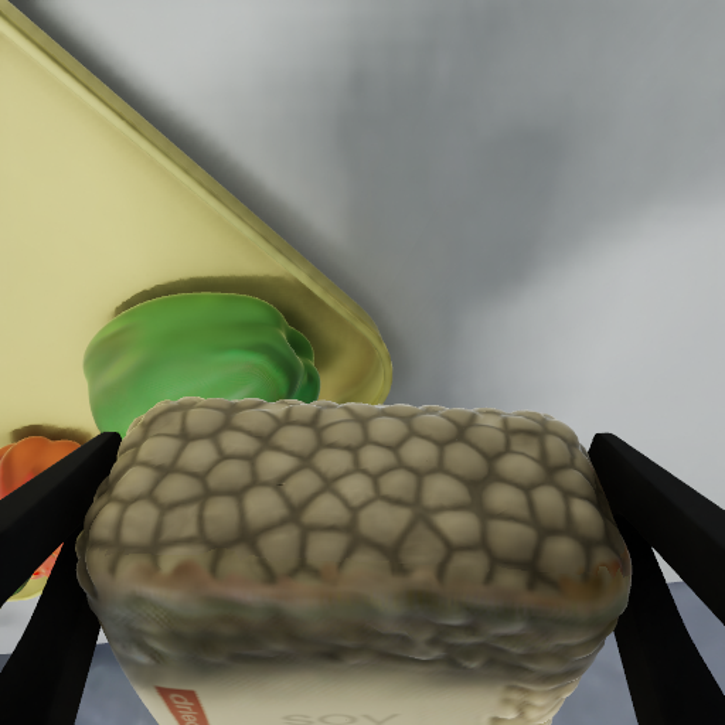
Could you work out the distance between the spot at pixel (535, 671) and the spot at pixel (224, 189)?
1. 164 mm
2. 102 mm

1.

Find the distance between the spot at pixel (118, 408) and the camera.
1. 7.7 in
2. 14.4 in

1.

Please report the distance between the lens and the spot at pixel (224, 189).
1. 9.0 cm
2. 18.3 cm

2.

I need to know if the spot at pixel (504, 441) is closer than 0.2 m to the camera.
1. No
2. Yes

2.

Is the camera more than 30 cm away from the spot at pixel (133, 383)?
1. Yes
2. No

2.

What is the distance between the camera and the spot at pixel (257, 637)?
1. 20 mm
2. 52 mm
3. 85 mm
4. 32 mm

3.

